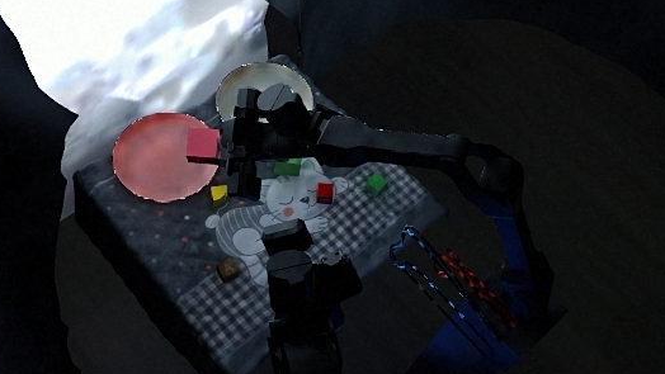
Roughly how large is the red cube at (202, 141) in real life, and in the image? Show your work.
Actual span ≈ 6.1 cm
Endpoints: (201, 163), (204, 128)
Span in pixels = √((204 - 201)² + (163 - 128)²) = 35 px
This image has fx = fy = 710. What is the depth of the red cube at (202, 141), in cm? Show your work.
Depth = focal length × actual span / span in pixels = 710 × 6.1 / 35 = 123.7 cm
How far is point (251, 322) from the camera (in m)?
1.214
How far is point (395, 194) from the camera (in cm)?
139.0
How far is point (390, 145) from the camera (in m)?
1.037
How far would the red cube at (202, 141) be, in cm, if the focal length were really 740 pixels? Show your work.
Depth = focal length × actual span / span in pixels = 740 × 6.1 / 35 = 129.0 cm
